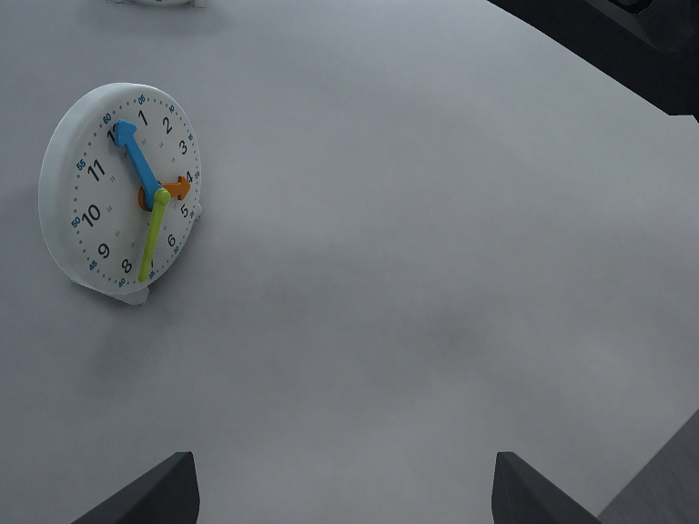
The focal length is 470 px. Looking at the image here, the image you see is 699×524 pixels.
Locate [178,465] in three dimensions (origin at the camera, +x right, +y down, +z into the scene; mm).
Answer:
(-30, 36, 83)

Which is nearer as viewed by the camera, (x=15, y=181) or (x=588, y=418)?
(x=15, y=181)

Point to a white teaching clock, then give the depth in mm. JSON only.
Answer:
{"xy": [118, 182], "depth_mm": 195}

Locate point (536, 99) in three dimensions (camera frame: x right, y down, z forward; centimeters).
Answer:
(17.3, -15.0, 42.8)

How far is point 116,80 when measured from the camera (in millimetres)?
299

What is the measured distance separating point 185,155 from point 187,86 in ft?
0.34

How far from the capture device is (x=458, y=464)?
23.8cm

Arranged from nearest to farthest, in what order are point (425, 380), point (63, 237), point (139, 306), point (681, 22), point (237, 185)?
point (681, 22) < point (63, 237) < point (139, 306) < point (425, 380) < point (237, 185)

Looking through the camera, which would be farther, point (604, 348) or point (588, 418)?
point (604, 348)

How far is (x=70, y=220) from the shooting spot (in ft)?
0.58

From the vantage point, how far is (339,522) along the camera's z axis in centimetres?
21.0

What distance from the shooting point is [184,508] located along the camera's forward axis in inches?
3.39

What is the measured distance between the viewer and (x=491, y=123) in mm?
390

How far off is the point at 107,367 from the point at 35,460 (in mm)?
43

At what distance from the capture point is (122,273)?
0.691ft

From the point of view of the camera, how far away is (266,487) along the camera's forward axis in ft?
0.69

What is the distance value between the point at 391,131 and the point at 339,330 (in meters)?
0.17

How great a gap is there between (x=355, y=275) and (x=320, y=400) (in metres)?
0.08
